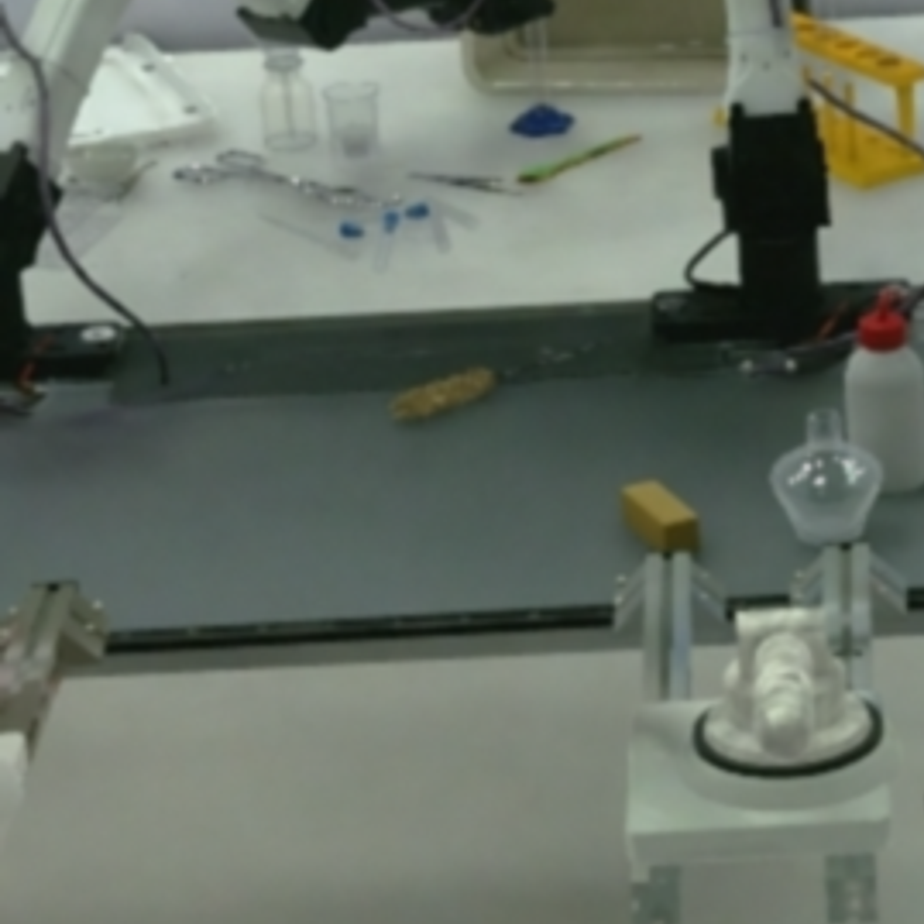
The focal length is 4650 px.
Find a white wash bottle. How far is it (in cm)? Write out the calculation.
Position in the image: (891, 420)
Edge pixels: (878, 309), (892, 494)
Size in pixels = √((892 - 878)² + (494 - 309)²) = 186 px
Actual size ≈ 13.1 cm
Depth = focal length × actual size / size in pixels = 4650 × 13.1 / 186 = 327.5 cm
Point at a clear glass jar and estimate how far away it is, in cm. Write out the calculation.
Position in the image: (297, 108)
Edge pixels: (288, 65), (288, 151)
Size in pixels = 151 - 65 = 86 px
Actual size ≈ 7.5 cm
Depth = focal length × actual size / size in pixels = 4650 × 7.5 / 86 = 405.5 cm
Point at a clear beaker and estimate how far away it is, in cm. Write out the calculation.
Position in the image: (358, 108)
Edge pixels: (349, 82), (354, 164)
Size in pixels = √((354 - 349)² + (164 - 82)²) = 82 px
Actual size ≈ 7.4 cm
Depth = focal length × actual size / size in pixels = 4650 × 7.4 / 82 = 419.6 cm
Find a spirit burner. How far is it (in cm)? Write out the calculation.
Position in the image: (819, 479)
Edge pixels: (797, 450), (861, 525)
Size in pixels = √((861 - 797)² + (525 - 450)²) = 99 px
Actual size ≈ 6.8 cm
Depth = focal length × actual size / size in pixels = 4650 × 6.8 / 99 = 319.4 cm
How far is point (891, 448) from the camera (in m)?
3.254
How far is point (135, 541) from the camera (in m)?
3.253
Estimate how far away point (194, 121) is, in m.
4.121
